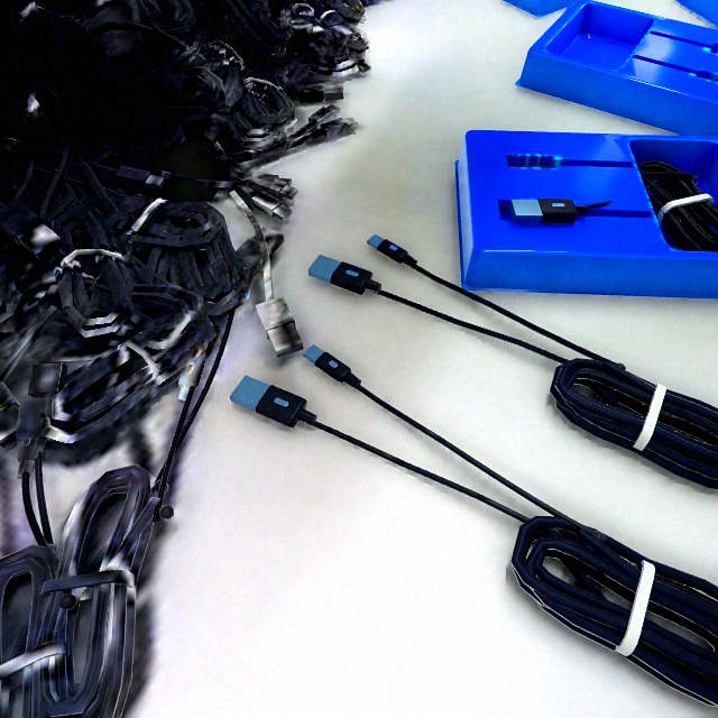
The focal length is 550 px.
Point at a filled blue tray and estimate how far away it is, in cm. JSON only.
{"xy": [592, 172], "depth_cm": 27.1}
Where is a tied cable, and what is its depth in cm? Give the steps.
Location: (644, 579)
Edges: (625, 658), (675, 568)
Span in pixels = √((675 − 625)² + (658 − 568)²) = 103 px
True span ≈ 3.1 cm
Distance = focal length × true span / span in pixels = 550 × 3.1 / 103 = 16.6 cm
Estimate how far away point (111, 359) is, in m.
0.22
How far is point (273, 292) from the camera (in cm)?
24.7
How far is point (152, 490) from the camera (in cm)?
19.0
